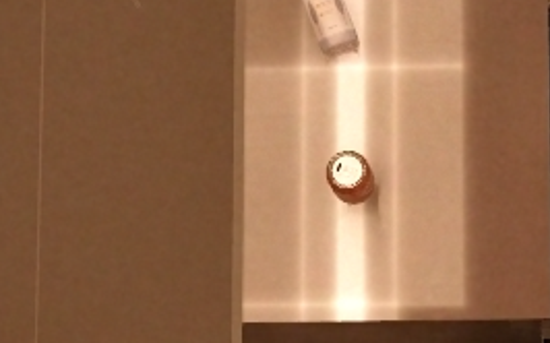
- Depth estimate for the soda can at (360, 180), please. (in meters) Tell me briefly.
- Measured from the camera, the soda can at (360, 180) is 3.8 meters away.
- Next, the distance between pixel (358, 153) and pixel (482, 189). (in meters) Tell me briefly.
- The straight-line distance between pixel (358, 153) and pixel (482, 189) is 0.2 meters.
- i need the depth for pixel (482, 189)
(in meters) Tell me briefly.
- The z-distance from the camera to pixel (482, 189) is 3.9 meters.
- What's the as-the-crow-flies distance from the soda can at (360, 180) to pixel (431, 333) (meters)? Tell me briefly.
- The distance separating the soda can at (360, 180) and pixel (431, 333) is roughly 0.4 meters.
- Pixel (333, 129) is how far from the camera (meters)? Tell me briefly.
- Measured from the camera, pixel (333, 129) is 4.0 meters away.
